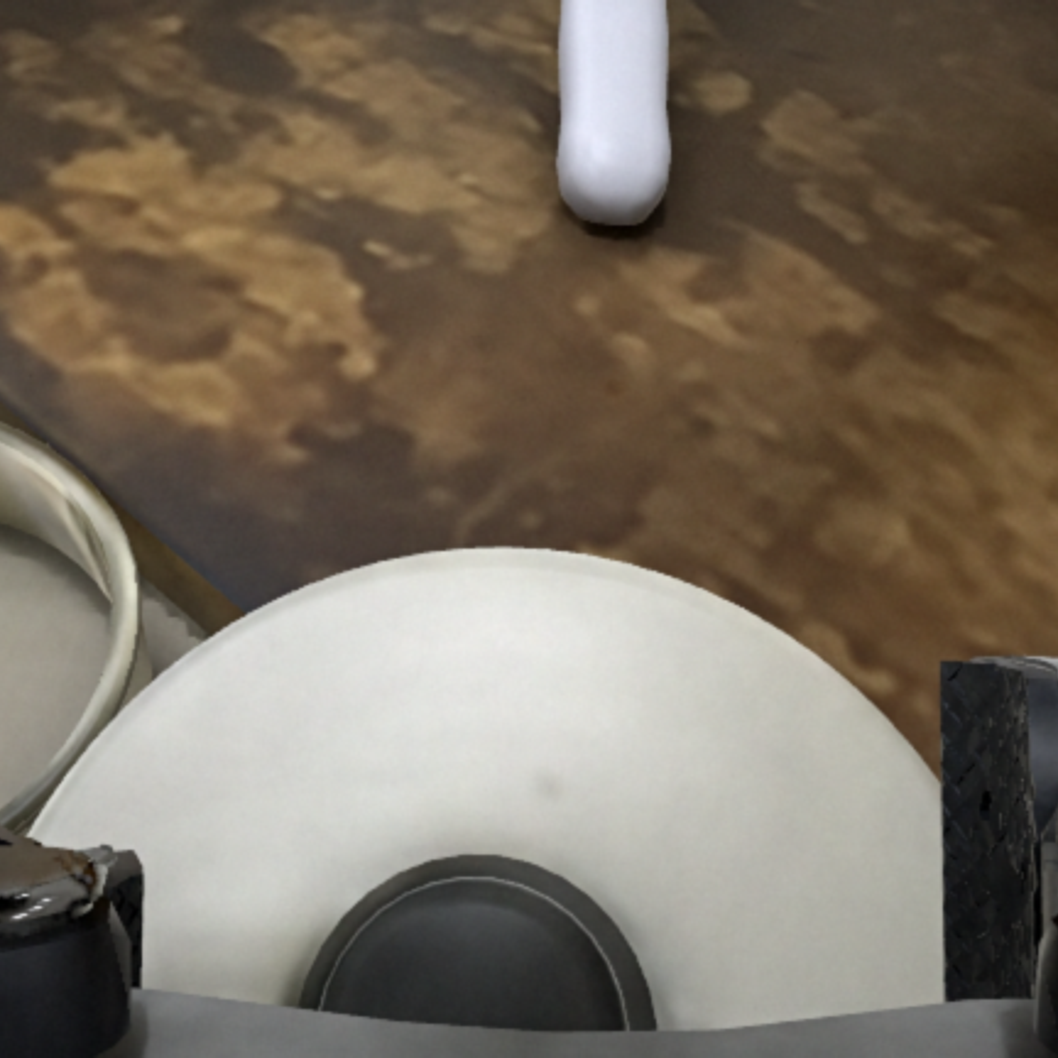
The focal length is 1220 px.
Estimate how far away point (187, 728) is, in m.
0.177
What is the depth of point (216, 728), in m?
0.177
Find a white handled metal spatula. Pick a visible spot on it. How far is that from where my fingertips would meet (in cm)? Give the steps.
Where the fingertips would meet: at (536, 922), depth ≈ 12.5 cm
White handled metal spatula: at (623, 57), depth ≈ 31.6 cm
Forward = object depth − fingertip depth = 31.6 − 12.5 = 19.1 cm
Right of the fingertips ≈ 2.7 cm
Down from the fingertips ≈ -16.2 cm
Distance = √(forward² + right² + down²) = √(19.1² + 2.7² + (-16.2)²) = 25.2 cm
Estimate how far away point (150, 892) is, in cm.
16.8
